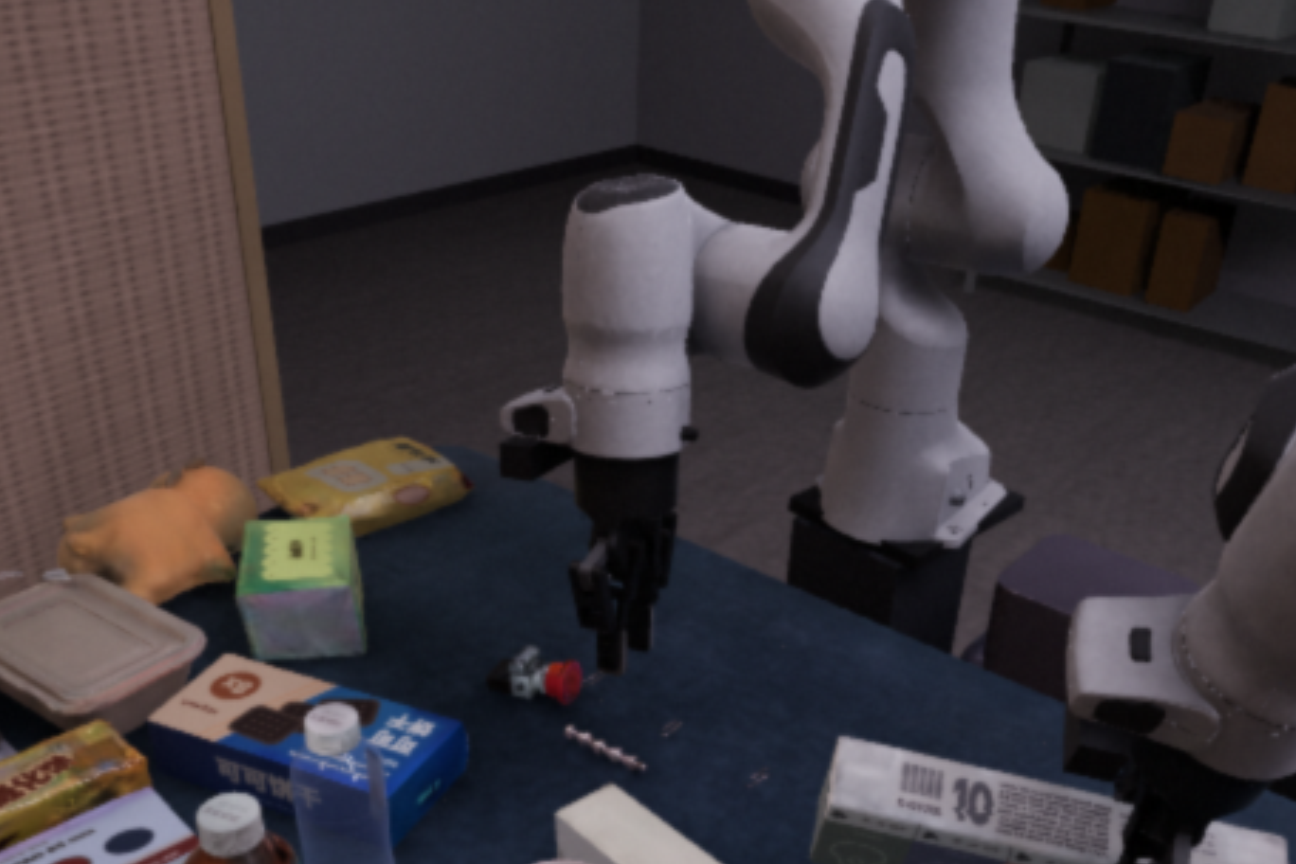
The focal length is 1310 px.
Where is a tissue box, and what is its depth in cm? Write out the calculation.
Position in the image: (291, 589)
Edge pixels: (236, 592), (360, 584)
Apparent size = √((360 − 236)² + (592 − 584)²) = 124 px
True size ≈ 10.2 cm
Distance = focal length × true size / apparent size = 1310 × 10.2 / 124 = 107.8 cm
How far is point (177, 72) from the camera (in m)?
1.43
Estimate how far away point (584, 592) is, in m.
0.92
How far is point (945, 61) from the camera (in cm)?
110.1
